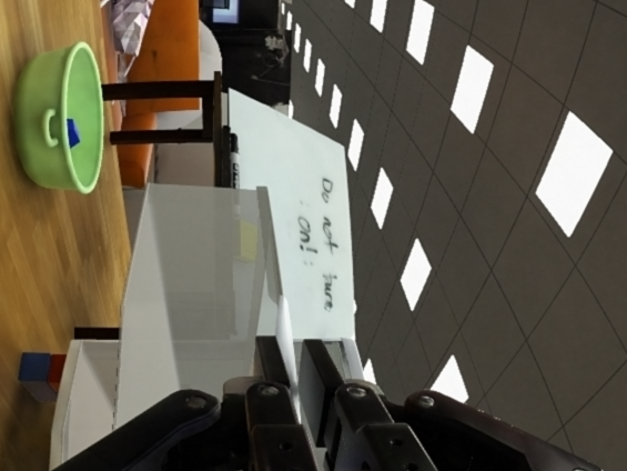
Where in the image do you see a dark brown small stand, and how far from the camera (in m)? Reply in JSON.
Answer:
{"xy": [195, 89], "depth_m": 0.667}

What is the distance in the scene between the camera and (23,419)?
0.36m

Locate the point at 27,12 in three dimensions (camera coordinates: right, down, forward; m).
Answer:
(-0.262, -0.228, 0.373)

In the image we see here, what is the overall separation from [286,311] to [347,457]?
84 millimetres

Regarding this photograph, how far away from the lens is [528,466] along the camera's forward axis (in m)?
0.10

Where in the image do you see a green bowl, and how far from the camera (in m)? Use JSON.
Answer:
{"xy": [58, 98], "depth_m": 0.355}

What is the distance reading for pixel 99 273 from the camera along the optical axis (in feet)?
2.31

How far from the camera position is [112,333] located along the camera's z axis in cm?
55.9

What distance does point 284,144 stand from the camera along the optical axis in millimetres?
776

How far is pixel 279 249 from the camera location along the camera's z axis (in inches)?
28.09

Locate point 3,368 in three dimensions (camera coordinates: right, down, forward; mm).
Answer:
(-255, 108, 327)

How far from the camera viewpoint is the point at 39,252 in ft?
1.42

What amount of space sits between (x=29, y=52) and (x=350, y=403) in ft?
1.48

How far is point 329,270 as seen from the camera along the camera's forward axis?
31.71 inches

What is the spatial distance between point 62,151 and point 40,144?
0.02 meters
